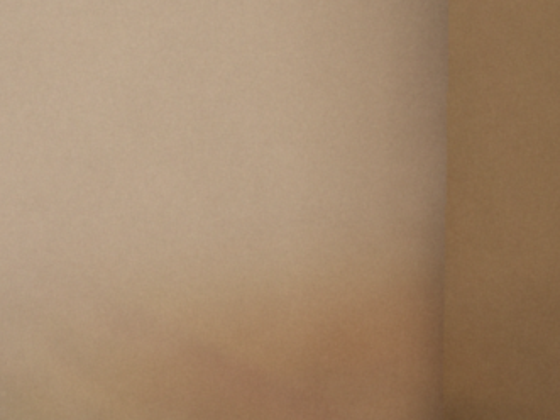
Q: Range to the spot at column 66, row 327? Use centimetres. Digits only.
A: 74.6
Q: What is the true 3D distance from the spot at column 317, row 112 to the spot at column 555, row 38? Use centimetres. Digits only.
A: 21.7
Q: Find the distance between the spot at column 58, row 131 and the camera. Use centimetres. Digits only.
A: 68.0
